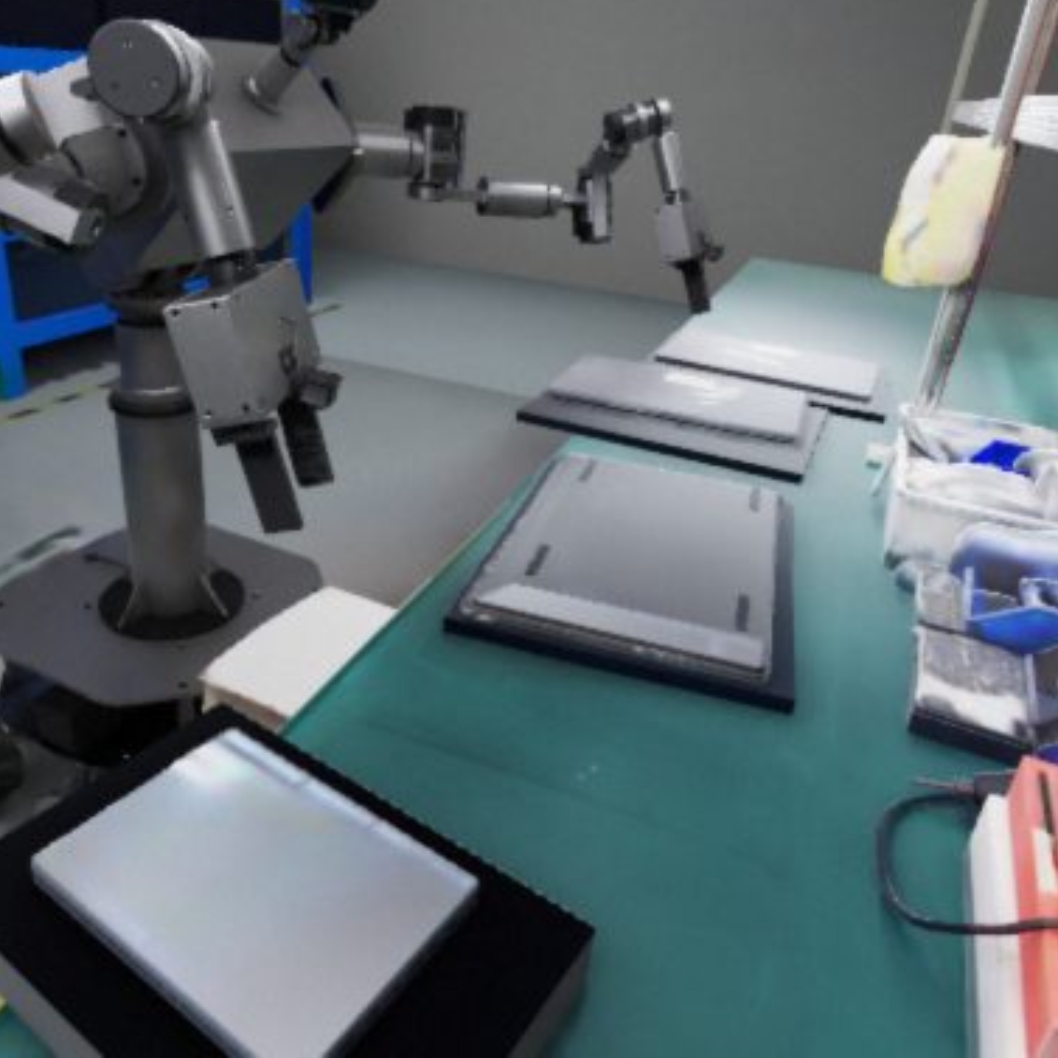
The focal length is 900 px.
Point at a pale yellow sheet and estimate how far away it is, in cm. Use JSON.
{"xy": [947, 183], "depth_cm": 112.1}
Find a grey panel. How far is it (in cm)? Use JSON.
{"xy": [666, 397], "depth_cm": 137.5}
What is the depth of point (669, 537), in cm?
92.6
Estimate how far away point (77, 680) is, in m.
1.397
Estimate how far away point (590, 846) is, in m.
0.602
